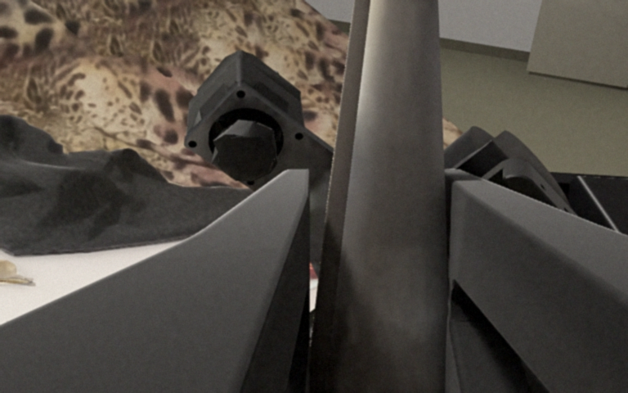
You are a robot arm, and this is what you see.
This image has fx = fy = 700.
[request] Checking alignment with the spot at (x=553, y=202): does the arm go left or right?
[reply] right
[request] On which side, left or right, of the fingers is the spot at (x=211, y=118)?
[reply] left
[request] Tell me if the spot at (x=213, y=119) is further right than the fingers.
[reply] no
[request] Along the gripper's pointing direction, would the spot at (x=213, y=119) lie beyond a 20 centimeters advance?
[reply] no
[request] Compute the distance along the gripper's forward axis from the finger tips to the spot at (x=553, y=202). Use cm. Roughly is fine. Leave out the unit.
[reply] 8
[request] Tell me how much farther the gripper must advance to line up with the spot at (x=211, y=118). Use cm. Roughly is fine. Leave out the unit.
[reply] 10
